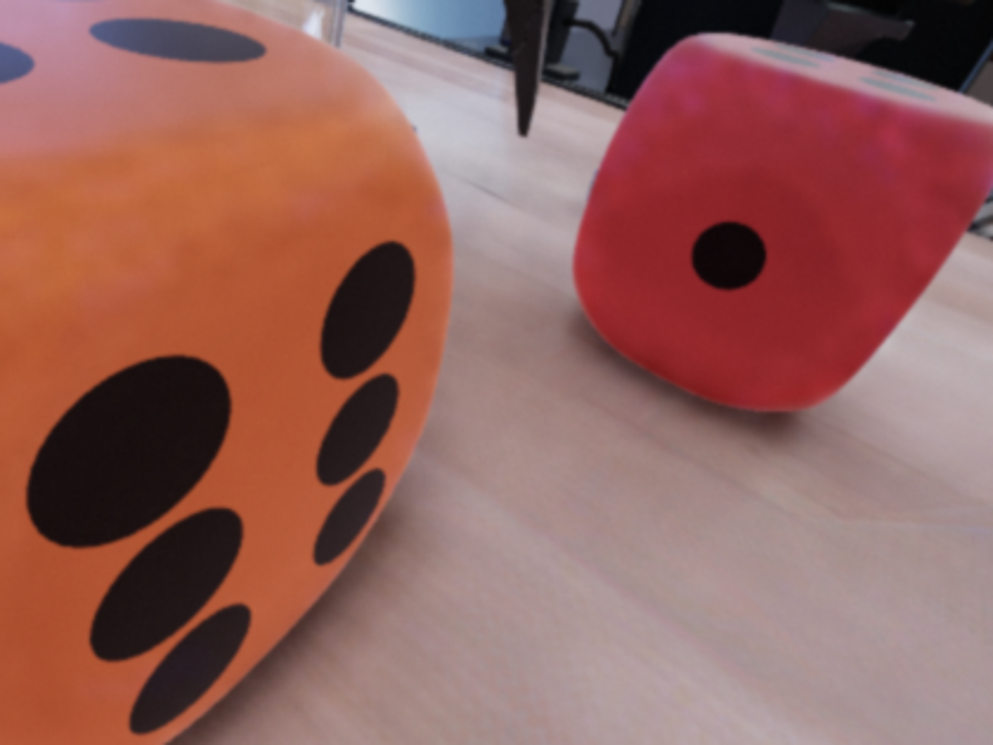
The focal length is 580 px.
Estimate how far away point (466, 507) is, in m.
0.12
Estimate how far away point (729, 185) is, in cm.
13.4
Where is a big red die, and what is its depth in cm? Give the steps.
Pixel: (807, 185)
Edges: (612, 135), (924, 291)
Span in the image = √((924 − 612)² + (291 − 135)²) = 349 px
True span ≈ 7.7 cm
Depth = focal length × true span / span in the image = 580 × 7.7 / 349 = 12.8 cm
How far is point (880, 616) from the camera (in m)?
0.12
